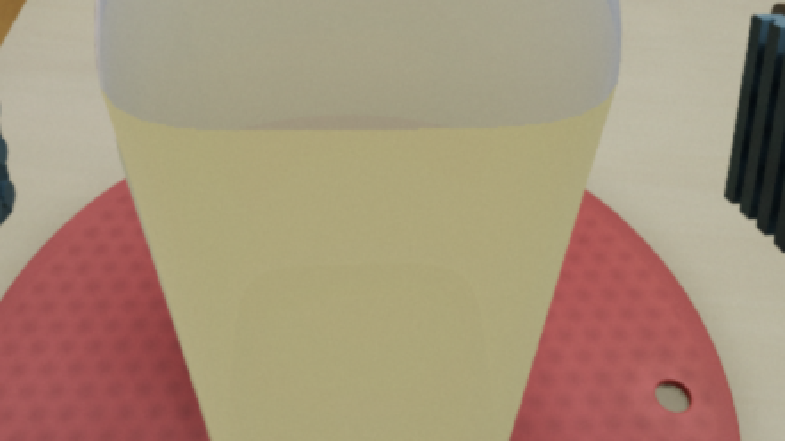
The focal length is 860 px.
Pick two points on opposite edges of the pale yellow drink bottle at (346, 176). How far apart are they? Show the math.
Real size ≈ 5.3 cm
Edge pixels: (125, 176), (588, 176)
Size in the image = 588 - 125 = 463 px
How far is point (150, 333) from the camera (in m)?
0.207
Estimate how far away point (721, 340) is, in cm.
21.1
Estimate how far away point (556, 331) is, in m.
0.208
